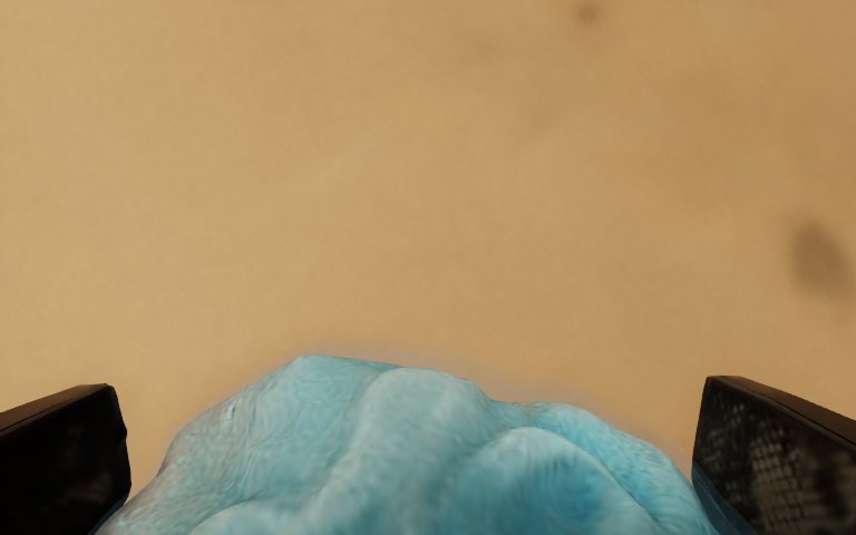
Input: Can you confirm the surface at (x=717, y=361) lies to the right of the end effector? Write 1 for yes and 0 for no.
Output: 1
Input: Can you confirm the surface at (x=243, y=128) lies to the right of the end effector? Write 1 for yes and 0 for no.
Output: 0
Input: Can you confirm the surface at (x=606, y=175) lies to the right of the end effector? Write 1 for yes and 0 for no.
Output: 1
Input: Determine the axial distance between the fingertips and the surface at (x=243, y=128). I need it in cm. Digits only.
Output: 7.0
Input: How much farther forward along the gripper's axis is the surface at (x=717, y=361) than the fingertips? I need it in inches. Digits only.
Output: 2.0
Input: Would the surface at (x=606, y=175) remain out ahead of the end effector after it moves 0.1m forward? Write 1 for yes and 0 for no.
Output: 0
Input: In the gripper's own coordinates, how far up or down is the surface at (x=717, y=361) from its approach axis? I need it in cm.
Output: down by 1.3
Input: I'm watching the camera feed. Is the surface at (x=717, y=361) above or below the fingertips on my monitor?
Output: above
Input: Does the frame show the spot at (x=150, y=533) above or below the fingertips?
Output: below
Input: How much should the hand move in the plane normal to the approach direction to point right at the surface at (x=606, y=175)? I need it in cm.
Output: right by 5.3, up by 3.6
